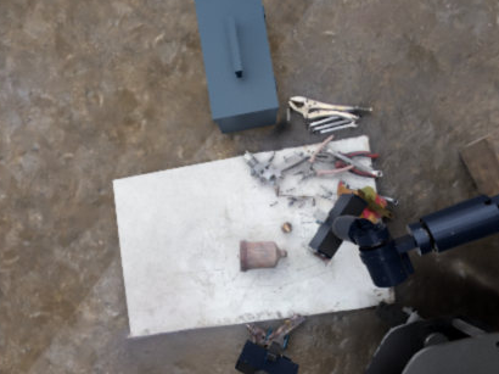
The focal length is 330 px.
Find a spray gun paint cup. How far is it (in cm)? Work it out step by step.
Location: (259, 257)
Edge pixels: (247, 255), (287, 254)
Apparent size = sqrt((287 - 247)^2 + (255 - 254)^2) = 40 px
Actual size: about 12.5 cm
Depth = focal length * actual size / apparent size = 330 * 12.5 / 40 = 103.1 cm
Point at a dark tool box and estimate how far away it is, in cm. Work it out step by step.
Location: (242, 46)
Edge pixels: (204, 63), (269, 52)
Apparent size = sqrt((269 - 204)^2 + (63 - 52)^2) = 66 px
Actual size: about 18.6 cm
Depth = focal length * actual size / apparent size = 330 * 18.6 / 66 = 93.0 cm
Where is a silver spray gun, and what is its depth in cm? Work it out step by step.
Location: (261, 168)
Edge pixels: (250, 174), (310, 158)
Apparent size = sqrt((310 - 250)^2 + (174 - 158)^2) = 62 px
Actual size: about 19.4 cm
Depth = focal length * actual size / apparent size = 330 * 19.4 / 62 = 103.3 cm
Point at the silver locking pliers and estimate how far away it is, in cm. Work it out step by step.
Location: (325, 111)
Edge pixels: (289, 105), (356, 116)
Apparent size = sqrt((356 - 289)^2 + (116 - 105)^2) = 68 px
Actual size: about 20.9 cm
Depth = focal length * actual size / apparent size = 330 * 20.9 / 68 = 101.4 cm
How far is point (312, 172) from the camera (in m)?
1.026
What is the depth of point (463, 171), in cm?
100.2
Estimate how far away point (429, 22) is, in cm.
102.9
